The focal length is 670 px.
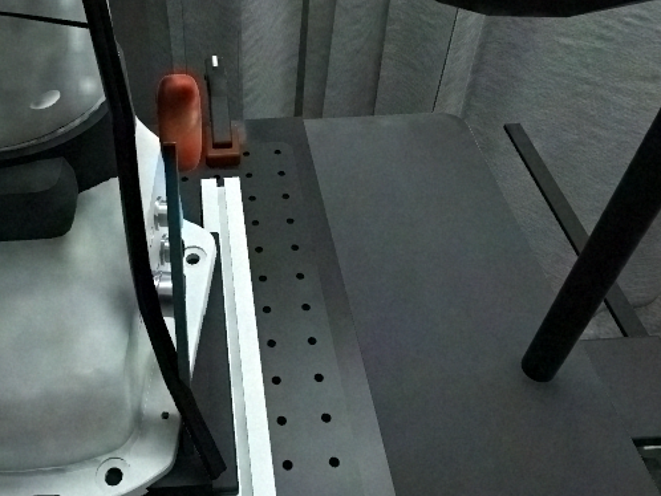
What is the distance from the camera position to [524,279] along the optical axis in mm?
495

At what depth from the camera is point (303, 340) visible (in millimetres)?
427

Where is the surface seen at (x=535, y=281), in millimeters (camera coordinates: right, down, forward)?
(135, 21, 495)

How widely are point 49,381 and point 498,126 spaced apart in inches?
46.48

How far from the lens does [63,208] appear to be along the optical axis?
263 millimetres

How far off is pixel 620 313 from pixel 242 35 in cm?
65.1

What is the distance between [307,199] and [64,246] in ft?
0.870

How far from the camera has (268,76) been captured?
1.075 meters

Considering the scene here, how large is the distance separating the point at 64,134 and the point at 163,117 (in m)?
0.045

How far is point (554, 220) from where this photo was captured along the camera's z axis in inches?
54.37

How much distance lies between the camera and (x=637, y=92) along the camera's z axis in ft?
3.722

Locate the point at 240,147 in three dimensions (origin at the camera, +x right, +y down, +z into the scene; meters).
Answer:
(-0.075, -0.082, 0.538)

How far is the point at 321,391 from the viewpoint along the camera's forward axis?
40.6 cm

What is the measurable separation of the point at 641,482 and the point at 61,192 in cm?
34.5

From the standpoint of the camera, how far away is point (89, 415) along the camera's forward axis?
0.948 ft

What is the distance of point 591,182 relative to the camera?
1.278 m

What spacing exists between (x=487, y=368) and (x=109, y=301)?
0.252 m

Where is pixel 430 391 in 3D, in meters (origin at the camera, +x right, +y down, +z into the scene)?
(0.056, 0.085, 0.430)
